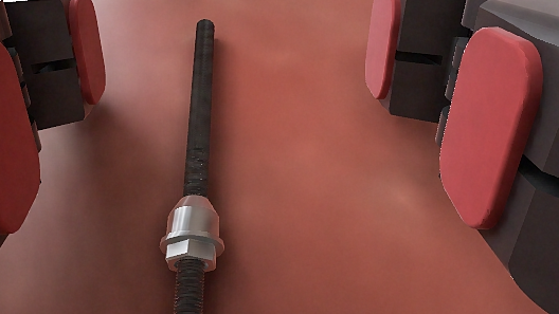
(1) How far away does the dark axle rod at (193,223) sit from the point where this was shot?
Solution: roughly 12.4 centimeters
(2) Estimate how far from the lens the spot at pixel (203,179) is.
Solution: roughly 14.0 centimeters
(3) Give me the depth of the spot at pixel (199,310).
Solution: roughly 11.5 centimeters
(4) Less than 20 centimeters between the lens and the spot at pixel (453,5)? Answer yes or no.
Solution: yes
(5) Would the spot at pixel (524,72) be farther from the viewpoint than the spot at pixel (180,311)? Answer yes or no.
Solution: no
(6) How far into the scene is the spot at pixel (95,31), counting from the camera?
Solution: roughly 14.4 centimeters
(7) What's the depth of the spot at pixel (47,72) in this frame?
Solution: roughly 11.9 centimeters
